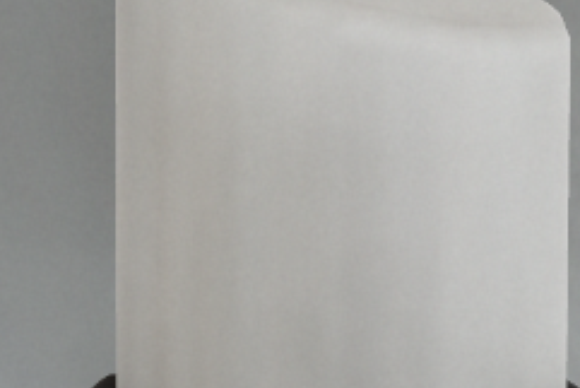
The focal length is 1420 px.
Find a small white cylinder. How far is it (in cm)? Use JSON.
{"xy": [347, 138], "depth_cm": 9.1}
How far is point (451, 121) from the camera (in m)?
0.092
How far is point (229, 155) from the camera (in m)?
0.093
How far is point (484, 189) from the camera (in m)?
0.094
